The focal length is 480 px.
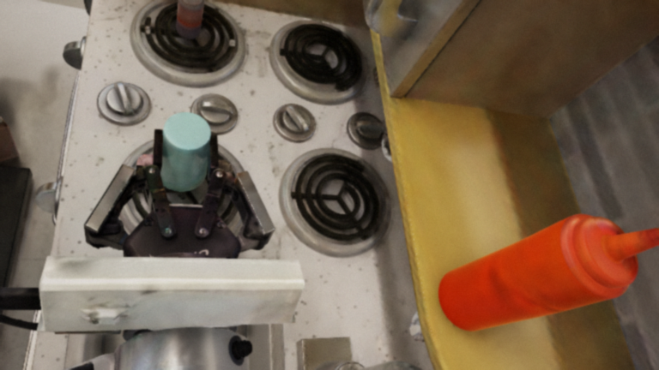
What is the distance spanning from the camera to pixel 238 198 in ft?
1.328

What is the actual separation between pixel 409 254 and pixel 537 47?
5.68 inches

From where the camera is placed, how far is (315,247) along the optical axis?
508 mm

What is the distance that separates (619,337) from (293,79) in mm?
438

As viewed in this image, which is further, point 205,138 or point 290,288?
point 205,138

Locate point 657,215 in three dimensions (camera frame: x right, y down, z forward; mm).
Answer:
(190, 18, 276)

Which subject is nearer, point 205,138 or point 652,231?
point 652,231

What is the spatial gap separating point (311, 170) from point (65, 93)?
2.696 feet

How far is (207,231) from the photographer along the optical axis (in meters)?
0.356

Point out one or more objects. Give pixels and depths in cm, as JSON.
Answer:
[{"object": "cylinder", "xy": [187, 22], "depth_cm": 53.1}, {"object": "stove knob", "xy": [129, 104], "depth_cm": 49.7}]

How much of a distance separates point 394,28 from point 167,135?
208 mm

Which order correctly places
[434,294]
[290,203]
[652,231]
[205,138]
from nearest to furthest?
[652,231] → [434,294] → [205,138] → [290,203]

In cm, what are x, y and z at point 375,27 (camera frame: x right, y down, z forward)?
(2.7, -9.3, 28.3)

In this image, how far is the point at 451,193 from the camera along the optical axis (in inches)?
11.53

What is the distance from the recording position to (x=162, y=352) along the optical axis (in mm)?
280

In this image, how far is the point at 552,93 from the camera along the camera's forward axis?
1.074 feet

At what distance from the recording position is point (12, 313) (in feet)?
2.867

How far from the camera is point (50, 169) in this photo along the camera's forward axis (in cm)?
100.9
